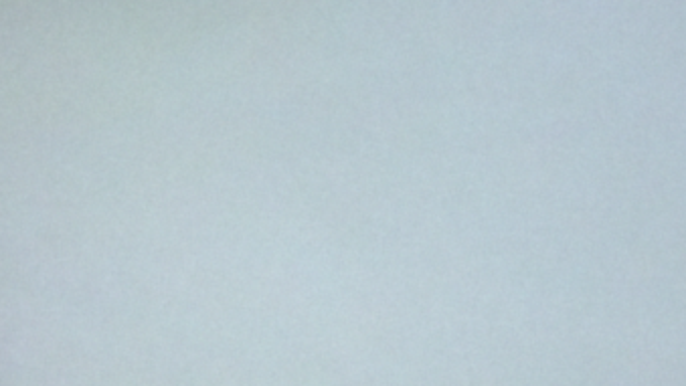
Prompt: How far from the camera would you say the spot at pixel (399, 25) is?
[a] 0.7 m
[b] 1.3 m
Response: [b]

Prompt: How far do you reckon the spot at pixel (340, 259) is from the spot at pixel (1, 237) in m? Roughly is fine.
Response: 0.1 m

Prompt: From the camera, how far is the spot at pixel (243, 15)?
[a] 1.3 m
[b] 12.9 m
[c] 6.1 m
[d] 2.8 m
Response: [a]

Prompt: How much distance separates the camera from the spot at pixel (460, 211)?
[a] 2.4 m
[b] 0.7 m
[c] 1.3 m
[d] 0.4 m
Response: [c]

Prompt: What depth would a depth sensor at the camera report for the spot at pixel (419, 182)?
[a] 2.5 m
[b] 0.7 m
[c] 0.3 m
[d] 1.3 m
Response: [d]

